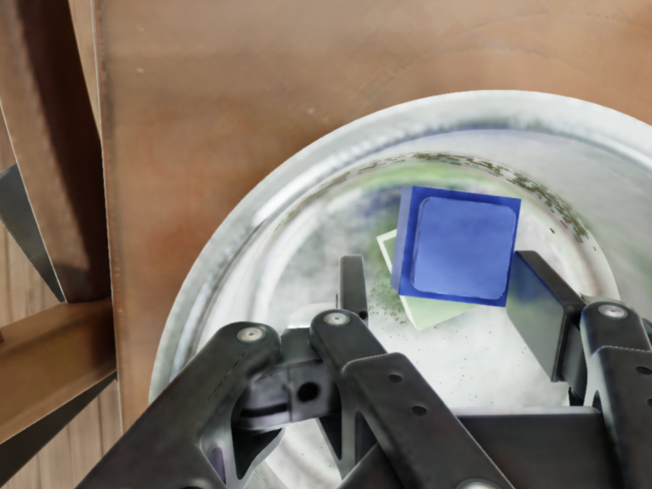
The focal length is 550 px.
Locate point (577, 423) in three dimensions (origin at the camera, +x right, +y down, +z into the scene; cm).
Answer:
(4.2, 3.0, 9.1)

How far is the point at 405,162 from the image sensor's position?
189mm

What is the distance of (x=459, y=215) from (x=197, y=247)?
3.75 inches

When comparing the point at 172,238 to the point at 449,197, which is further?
the point at 172,238

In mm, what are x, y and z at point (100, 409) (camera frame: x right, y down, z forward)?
(-401, 292, 983)

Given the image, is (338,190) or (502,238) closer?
(502,238)

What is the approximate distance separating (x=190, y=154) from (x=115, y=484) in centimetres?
13.5

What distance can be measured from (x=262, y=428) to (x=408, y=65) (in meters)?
0.134

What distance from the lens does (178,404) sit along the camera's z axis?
0.310 ft

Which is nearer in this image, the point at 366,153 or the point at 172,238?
the point at 366,153

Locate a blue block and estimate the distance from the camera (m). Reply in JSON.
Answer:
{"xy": [448, 232], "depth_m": 0.152}

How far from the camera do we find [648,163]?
121 millimetres

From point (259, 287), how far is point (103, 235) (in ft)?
0.327

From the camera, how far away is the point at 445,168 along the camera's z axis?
0.191 m

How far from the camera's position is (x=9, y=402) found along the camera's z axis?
0.170 meters

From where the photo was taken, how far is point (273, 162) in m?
0.196

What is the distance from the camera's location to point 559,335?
0.132 meters

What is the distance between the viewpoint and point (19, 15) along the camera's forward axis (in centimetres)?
22.7
